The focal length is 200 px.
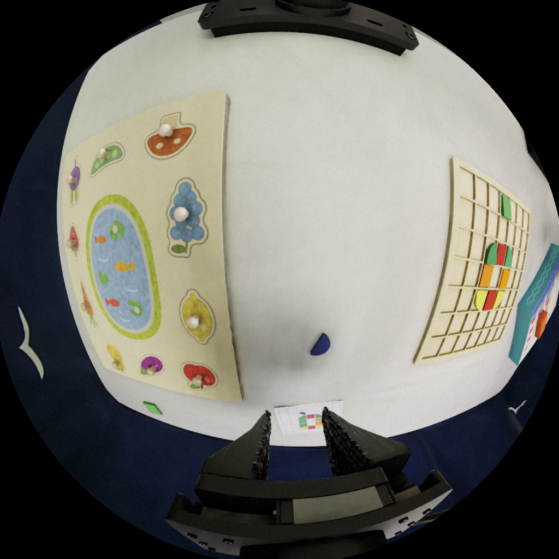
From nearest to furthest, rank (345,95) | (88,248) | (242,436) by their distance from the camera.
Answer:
(242,436), (345,95), (88,248)

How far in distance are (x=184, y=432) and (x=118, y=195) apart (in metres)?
0.354

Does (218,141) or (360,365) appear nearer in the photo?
(218,141)

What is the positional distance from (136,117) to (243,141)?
0.366ft

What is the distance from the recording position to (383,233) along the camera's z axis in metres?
0.135

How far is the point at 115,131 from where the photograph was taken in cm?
10.1

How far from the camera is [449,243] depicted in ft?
0.426

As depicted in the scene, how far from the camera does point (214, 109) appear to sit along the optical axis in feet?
0.336

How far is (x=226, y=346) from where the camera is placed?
0.164m

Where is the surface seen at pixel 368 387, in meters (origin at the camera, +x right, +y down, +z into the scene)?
(0.103, 0.125, 0.188)

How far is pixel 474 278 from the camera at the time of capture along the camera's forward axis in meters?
0.141

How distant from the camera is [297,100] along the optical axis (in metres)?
0.104

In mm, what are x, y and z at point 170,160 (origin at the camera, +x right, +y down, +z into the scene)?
(-83, -90, 115)

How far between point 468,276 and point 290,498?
23.5 cm

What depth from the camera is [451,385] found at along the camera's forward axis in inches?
7.85

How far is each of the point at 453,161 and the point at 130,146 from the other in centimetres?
28.5

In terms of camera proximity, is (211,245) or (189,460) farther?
(189,460)

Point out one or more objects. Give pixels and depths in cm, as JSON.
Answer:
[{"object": "peg puzzle board", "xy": [117, 252], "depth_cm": 13.9}, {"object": "wooden grid board", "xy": [454, 300], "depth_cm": 14.9}, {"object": "grape puzzle inset", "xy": [187, 231], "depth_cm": 13.3}]
